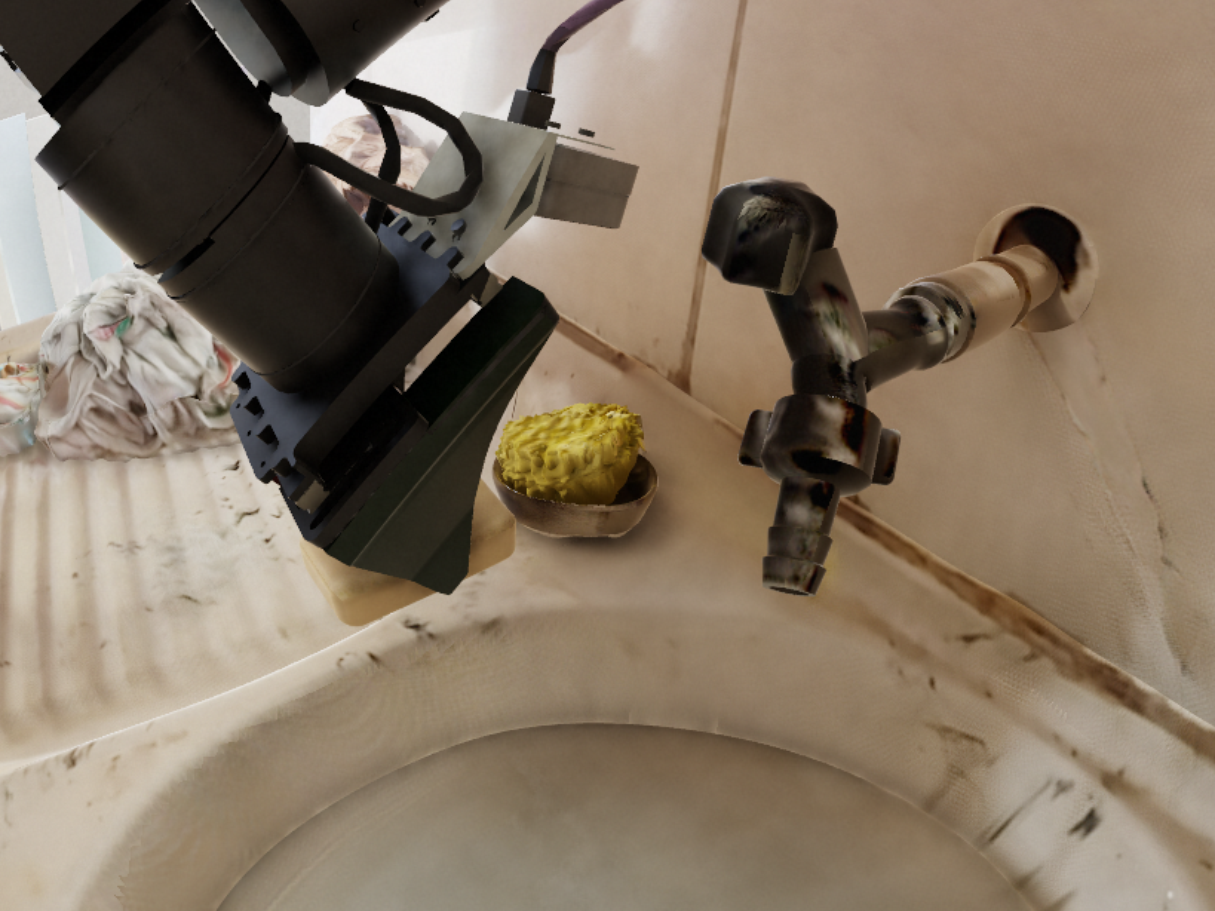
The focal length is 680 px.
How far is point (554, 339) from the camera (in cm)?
49.6
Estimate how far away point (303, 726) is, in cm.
24.4
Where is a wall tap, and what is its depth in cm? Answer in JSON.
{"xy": [825, 454], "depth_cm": 13.8}
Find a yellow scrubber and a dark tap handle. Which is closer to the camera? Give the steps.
Yellow scrubber: at (592, 441), depth ≈ 34.5 cm
Dark tap handle: at (764, 221), depth ≈ 14.1 cm
Depths: 14.1 < 34.5
Answer: dark tap handle
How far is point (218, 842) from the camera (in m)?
0.199
